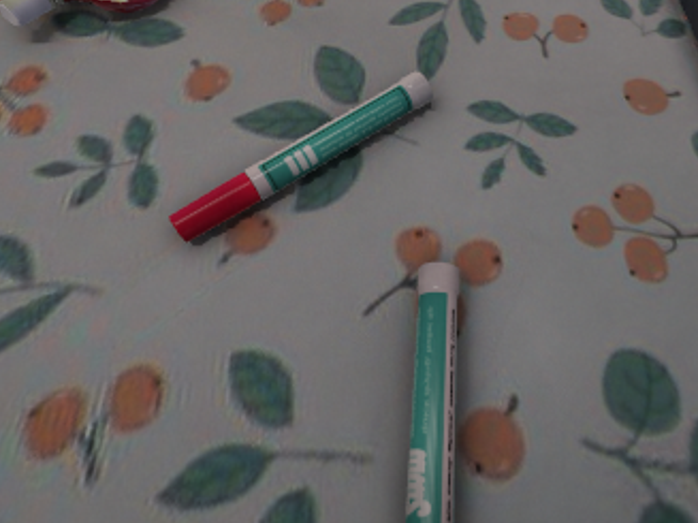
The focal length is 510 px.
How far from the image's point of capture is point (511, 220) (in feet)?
0.753

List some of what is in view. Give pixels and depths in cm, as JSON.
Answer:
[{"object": "white teal marker", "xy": [430, 517], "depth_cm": 17.5}]

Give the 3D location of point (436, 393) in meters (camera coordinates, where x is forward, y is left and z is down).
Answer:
(0.190, -0.035, 0.046)

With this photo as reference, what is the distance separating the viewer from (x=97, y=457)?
214 millimetres

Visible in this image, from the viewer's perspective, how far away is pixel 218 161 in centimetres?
26.2

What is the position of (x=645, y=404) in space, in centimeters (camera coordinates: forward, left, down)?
(19.2, -11.8, 5.4)

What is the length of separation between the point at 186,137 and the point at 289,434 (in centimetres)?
15.5

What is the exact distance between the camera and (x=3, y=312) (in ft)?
0.797

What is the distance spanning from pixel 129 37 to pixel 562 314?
0.926 feet

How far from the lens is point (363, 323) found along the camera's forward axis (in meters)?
0.220

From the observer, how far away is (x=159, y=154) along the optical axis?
26.8cm

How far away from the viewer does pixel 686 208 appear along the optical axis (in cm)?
22.1

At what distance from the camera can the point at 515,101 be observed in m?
0.256

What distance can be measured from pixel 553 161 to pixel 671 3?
0.491ft
